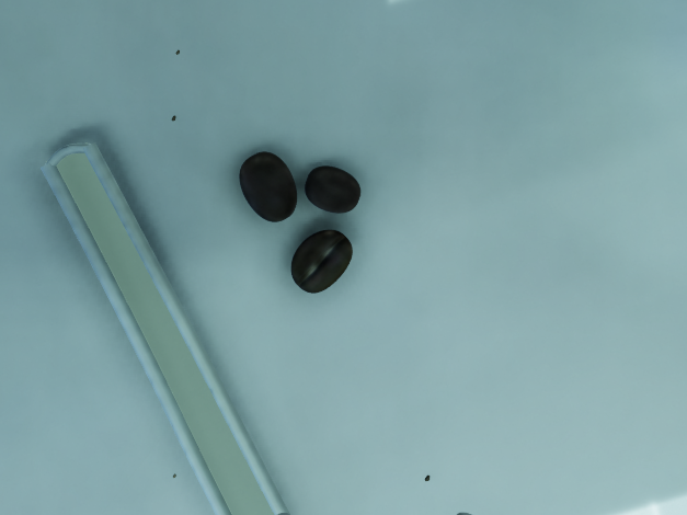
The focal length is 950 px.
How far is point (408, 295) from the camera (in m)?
0.169
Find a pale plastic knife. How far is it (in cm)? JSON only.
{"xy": [135, 270], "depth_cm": 16.5}
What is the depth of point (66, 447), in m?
0.175
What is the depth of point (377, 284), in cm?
16.9
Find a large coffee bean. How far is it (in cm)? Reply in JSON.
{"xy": [271, 203], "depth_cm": 16.1}
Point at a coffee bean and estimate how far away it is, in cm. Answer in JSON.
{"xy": [318, 270], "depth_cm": 16.3}
